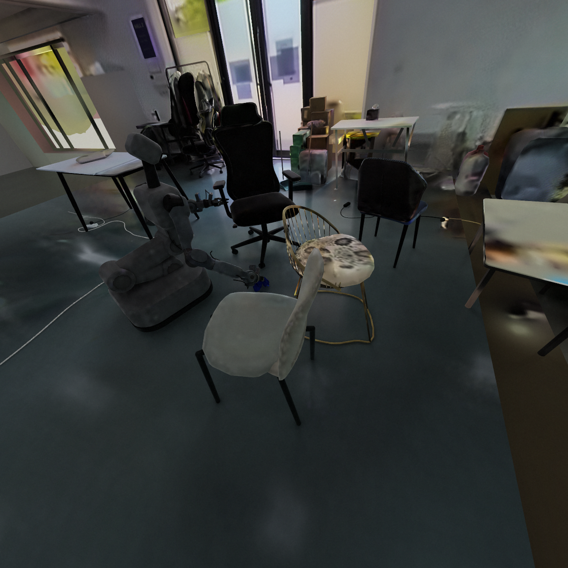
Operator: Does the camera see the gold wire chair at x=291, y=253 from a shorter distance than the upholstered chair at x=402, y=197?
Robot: yes
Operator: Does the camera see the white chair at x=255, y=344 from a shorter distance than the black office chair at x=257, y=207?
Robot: yes
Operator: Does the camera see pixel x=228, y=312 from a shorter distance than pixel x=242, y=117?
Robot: yes
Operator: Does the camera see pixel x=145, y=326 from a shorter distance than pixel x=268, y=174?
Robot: yes
